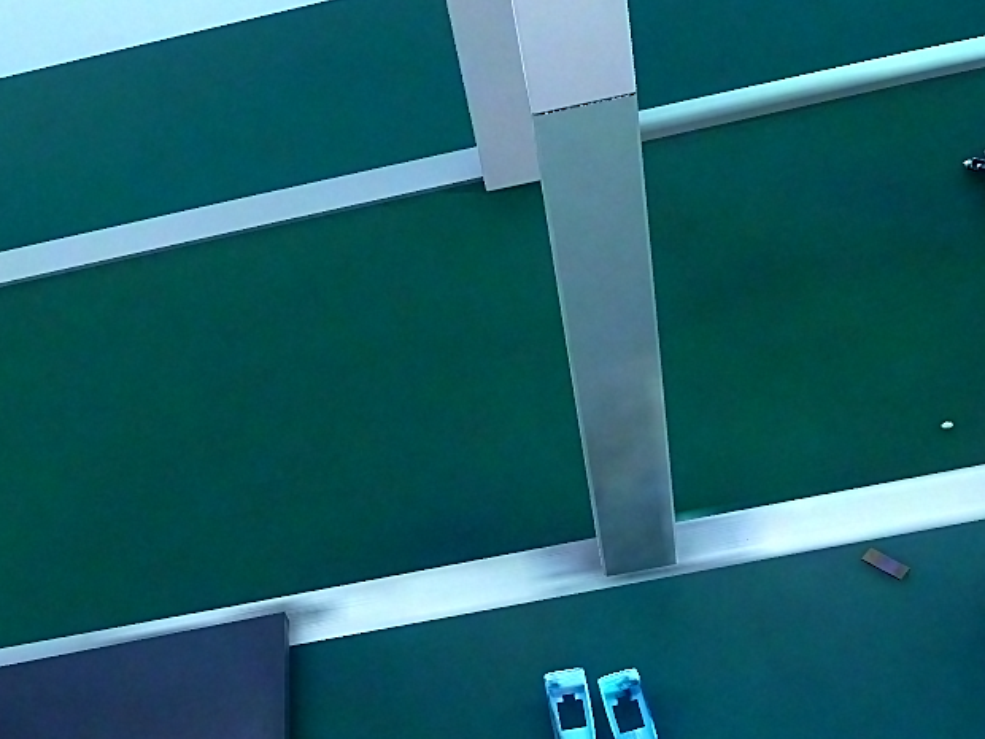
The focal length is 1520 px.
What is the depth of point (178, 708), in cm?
107.3
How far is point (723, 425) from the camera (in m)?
1.150
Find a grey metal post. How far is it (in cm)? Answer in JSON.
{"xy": [634, 488], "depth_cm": 100.9}
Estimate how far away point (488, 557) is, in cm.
112.1
